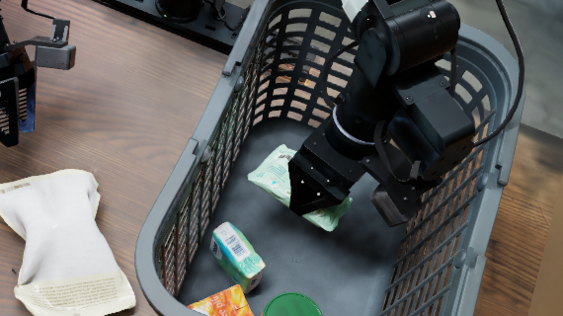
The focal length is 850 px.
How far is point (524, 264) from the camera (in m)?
1.110
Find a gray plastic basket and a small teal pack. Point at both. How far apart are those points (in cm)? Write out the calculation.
Gray plastic basket: pixel (295, 245), depth ≈ 105.0 cm
Small teal pack: pixel (228, 239), depth ≈ 98.7 cm
Gap in the image plane ≈ 8.4 cm
Depth gap = 105.0 − 98.7 = 6.3 cm
Total distance = √(gap in the image plane² + depth gap²) = √(8.4² + 6.3²) = 10.5 cm
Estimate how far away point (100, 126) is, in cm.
112.8
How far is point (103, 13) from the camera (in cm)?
122.2
